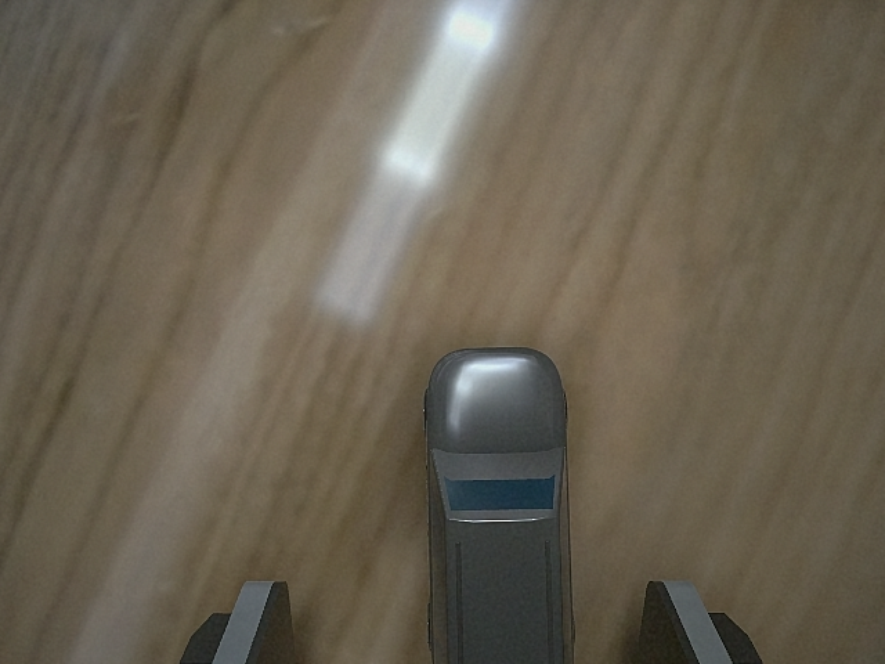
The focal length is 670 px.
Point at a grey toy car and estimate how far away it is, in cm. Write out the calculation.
Position in the image: (524, 484)
Endpoints: (427, 507), (569, 504)
Span in pixels = √((569 − 427)² + (507 − 504)²) = 142 px
True span ≈ 2.8 cm
Depth = focal length × true span / span in pixels = 670 × 2.8 / 142 = 13.2 cm
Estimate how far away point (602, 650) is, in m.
0.146
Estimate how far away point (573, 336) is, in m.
0.150
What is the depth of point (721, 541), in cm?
14.7
